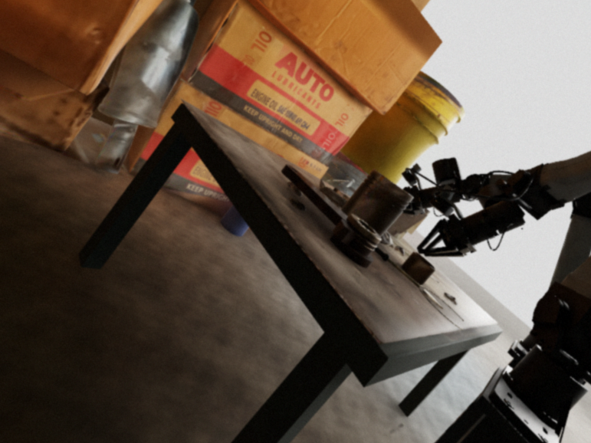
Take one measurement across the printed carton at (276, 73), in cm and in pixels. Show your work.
Actual span ≈ 33.0 cm
Edges: (242, 115), (299, 46)
Span in the image = sqrt((299 - 242)^2 + (115 - 46)^2) = 89 px
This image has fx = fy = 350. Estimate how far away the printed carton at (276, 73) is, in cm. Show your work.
Depth = focal length * actual span / span in the image = 350 * 33.0 / 89 = 129.8 cm
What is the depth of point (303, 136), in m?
1.464
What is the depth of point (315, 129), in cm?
147.6
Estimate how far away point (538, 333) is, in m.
0.422
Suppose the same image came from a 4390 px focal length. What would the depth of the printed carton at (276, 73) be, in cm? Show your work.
Depth = focal length * actual span / span in the image = 4390 * 33.0 / 89 = 1627.8 cm
